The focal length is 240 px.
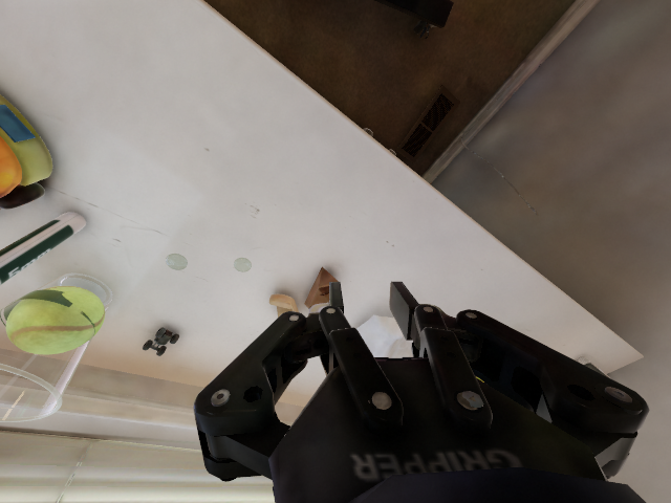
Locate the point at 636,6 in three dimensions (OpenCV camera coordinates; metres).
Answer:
(1.018, -0.834, 0.866)

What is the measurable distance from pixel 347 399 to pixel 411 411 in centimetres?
1.9

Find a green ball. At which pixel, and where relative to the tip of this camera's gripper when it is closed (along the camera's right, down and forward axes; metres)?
[99, 318], offset (-0.260, 0.037, 0.060)

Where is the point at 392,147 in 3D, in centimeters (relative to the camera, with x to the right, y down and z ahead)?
(29.6, -55.7, 128.5)

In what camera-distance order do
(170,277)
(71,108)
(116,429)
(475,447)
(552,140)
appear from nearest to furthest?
(475,447)
(71,108)
(170,277)
(116,429)
(552,140)

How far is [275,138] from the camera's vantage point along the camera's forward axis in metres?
0.195

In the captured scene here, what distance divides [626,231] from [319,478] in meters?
0.949

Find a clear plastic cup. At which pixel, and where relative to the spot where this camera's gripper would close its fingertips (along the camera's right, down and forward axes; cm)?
(27, 332), offset (-26.0, 3.3, 0.5)

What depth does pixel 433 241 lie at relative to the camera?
0.281 m

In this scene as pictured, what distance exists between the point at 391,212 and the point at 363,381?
0.201 m

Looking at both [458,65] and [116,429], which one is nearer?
[116,429]

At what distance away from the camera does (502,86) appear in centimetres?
118.1

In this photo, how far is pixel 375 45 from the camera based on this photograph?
1030mm

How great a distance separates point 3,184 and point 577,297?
39.89 inches

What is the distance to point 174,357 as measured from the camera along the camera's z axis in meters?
0.340

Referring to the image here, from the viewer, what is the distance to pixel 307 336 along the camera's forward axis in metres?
0.113

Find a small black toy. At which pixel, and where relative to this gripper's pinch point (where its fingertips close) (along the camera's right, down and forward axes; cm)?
(160,334), offset (-23.9, 7.4, 11.9)

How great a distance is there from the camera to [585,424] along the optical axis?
7.3 centimetres

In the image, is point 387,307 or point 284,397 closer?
point 387,307

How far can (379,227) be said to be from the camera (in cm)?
26.0
